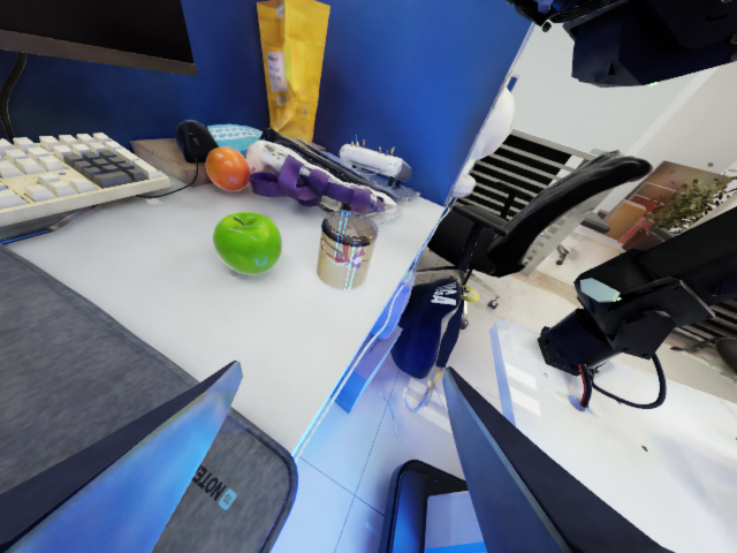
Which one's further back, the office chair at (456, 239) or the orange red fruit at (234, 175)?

the office chair

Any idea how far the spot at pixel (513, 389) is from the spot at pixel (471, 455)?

9.8 inches

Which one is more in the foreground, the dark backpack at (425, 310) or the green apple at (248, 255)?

the green apple

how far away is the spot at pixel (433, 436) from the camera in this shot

34.4 inches

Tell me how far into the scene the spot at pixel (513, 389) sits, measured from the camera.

10.3 inches

